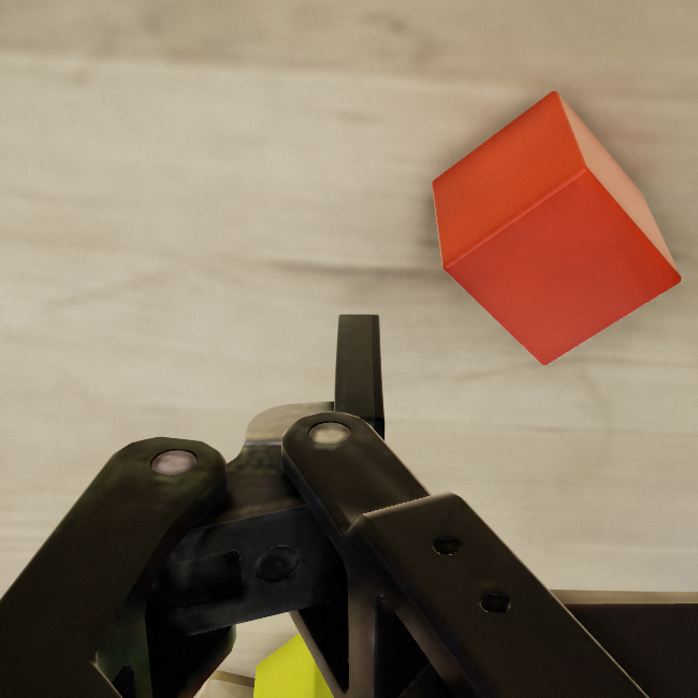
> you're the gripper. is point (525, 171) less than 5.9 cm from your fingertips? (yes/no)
yes
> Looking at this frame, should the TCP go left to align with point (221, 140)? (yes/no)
yes
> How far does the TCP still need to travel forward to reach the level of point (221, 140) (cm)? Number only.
2.6
